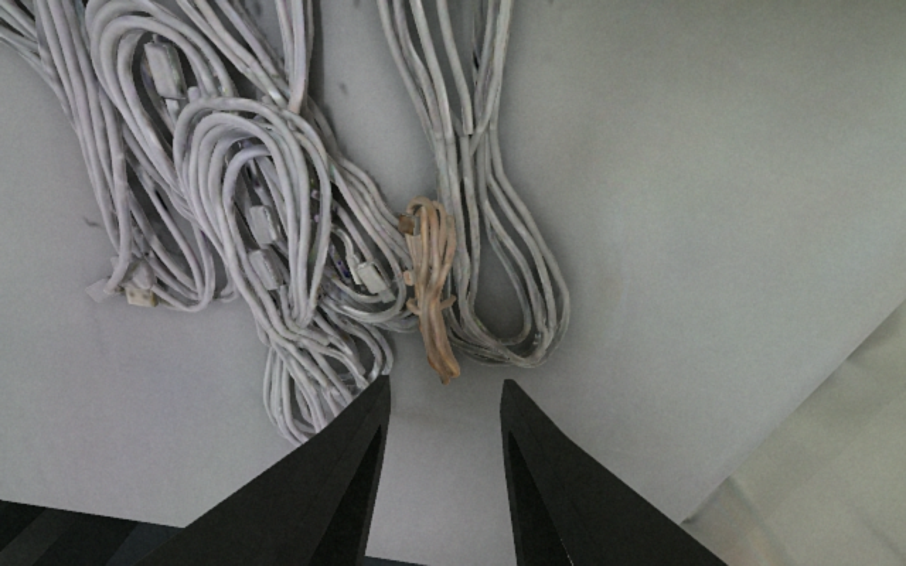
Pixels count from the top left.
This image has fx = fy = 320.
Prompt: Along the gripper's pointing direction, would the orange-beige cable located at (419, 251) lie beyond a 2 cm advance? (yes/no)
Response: Yes.

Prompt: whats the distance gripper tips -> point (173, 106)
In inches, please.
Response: Around 5.8 in, I'd say.

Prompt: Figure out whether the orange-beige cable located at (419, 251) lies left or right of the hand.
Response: That's left.

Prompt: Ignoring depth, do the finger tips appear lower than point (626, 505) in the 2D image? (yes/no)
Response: No.

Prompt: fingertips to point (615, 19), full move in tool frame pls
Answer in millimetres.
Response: Using the gripper's own axes, the move from the fingertips to point (615, 19) is 62 mm to the right, 113 mm up and 71 mm forward.

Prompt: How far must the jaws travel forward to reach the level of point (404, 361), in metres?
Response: Close to 0.069 m.

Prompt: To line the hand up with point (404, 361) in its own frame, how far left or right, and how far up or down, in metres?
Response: The sideways and vertical offset from the gripper's axis to point (404, 361) is 0.026 m to the left and 0.045 m down.

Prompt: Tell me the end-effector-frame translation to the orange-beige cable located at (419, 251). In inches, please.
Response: The gripper should go 0.5 in to the left, 1.2 in up and 2.0 in forward.

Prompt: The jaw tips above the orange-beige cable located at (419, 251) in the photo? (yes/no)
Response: No.

